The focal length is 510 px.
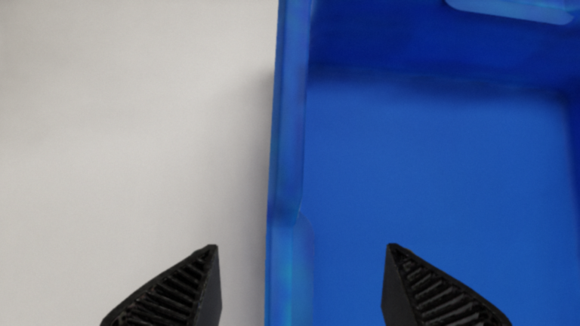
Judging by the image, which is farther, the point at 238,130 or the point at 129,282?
the point at 238,130

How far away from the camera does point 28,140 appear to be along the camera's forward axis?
256 millimetres

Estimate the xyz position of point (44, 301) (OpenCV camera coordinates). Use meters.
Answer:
(-0.118, 0.066, 0.244)

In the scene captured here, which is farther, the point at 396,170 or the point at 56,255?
the point at 396,170

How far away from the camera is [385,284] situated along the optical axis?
0.17m

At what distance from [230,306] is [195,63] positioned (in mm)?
134

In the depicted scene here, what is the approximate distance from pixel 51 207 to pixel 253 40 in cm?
14.2

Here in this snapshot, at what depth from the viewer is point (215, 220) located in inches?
10.68

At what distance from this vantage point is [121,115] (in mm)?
269

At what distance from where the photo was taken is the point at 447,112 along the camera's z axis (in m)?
0.32

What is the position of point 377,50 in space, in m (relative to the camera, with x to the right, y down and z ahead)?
(0.050, -0.064, 0.289)

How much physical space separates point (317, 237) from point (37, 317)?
0.474 feet

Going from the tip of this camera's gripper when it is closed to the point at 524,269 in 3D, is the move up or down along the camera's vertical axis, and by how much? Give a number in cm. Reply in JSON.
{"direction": "down", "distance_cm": 2.8}

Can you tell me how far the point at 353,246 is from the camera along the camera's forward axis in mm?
285

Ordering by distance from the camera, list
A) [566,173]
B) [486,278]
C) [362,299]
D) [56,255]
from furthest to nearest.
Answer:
1. [566,173]
2. [486,278]
3. [362,299]
4. [56,255]

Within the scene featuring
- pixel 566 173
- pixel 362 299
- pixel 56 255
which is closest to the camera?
pixel 56 255

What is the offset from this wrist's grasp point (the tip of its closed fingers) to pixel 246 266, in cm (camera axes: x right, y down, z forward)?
(-2.7, 1.9, 9.5)

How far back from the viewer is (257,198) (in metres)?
0.28

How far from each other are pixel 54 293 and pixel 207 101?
0.12 meters

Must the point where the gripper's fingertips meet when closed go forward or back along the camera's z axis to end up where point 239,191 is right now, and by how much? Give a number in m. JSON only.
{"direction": "forward", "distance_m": 0.101}

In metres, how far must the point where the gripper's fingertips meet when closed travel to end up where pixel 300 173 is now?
0.04

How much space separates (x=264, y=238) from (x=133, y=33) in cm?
13.3

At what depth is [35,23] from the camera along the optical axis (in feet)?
0.88

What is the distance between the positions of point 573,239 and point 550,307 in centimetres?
4.7

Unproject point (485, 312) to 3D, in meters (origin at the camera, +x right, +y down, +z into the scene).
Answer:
(0.053, 0.041, 0.138)

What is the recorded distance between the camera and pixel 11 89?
258 mm

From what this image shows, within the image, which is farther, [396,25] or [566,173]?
[566,173]
